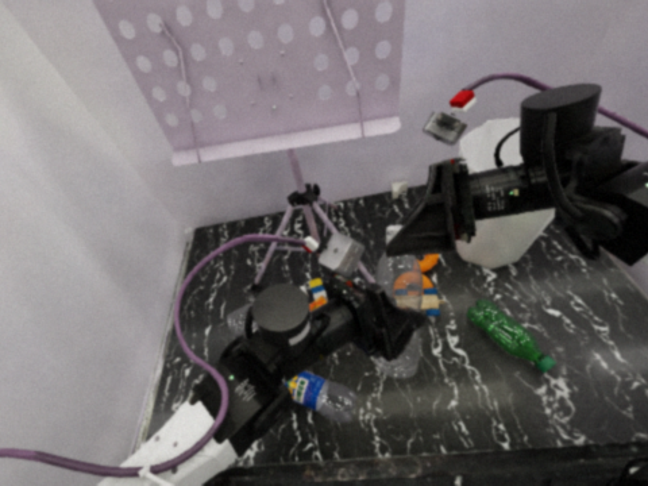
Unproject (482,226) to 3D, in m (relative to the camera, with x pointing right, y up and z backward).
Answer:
(0.329, 0.036, -0.670)

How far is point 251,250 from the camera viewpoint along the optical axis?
3.050ft

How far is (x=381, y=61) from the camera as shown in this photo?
0.44 meters

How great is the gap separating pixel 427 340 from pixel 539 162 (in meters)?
0.47

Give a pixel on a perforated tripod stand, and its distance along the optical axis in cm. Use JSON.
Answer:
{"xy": [281, 105], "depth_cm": 47.4}

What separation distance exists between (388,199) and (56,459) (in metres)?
0.92

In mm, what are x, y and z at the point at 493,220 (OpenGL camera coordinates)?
(334, 45, -640)

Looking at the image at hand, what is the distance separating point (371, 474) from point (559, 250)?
0.67m

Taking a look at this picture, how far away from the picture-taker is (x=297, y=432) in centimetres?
60.6

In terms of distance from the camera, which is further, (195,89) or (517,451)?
(517,451)

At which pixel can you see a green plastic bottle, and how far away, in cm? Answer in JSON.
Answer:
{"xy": [520, 340], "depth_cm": 61.2}

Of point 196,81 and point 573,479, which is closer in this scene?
point 196,81

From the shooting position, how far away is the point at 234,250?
37.03 inches

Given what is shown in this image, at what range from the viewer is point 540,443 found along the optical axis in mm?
559

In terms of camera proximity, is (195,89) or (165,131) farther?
(165,131)

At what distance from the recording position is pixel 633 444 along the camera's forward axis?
0.56m

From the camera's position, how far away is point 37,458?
0.750 ft

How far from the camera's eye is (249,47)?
412 millimetres

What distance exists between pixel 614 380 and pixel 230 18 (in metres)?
0.89
